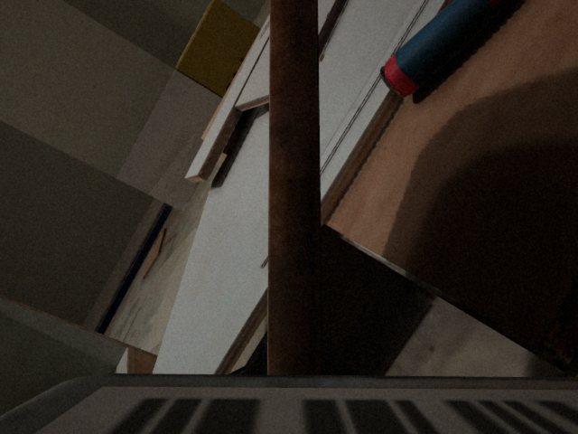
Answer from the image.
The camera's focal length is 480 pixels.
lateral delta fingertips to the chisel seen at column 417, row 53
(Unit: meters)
0.090 m to the right

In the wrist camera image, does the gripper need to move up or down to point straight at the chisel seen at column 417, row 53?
up

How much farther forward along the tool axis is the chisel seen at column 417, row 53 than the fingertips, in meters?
around 0.222 m

